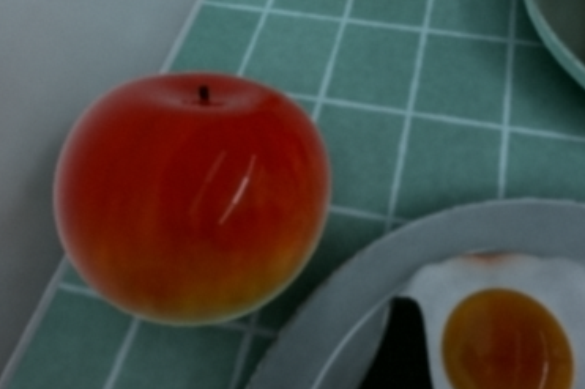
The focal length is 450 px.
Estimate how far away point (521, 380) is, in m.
0.122
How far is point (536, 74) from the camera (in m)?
0.198
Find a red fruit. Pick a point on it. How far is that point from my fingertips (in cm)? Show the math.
Where the fingertips would meet: at (531, 332), depth ≈ 10.9 cm
Red fruit: at (199, 158), depth ≈ 10.1 cm
Ahead = object depth - fingertip depth = 10.1 - 10.9 = -0.8 cm
Right of the fingertips ≈ -7.7 cm
Down from the fingertips ≈ -4.2 cm
Distance = √(ahead² + right² + down²) = √((-0.8)² + (-7.7)² + (-4.2)²) = 8.8 cm
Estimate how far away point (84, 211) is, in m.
0.100
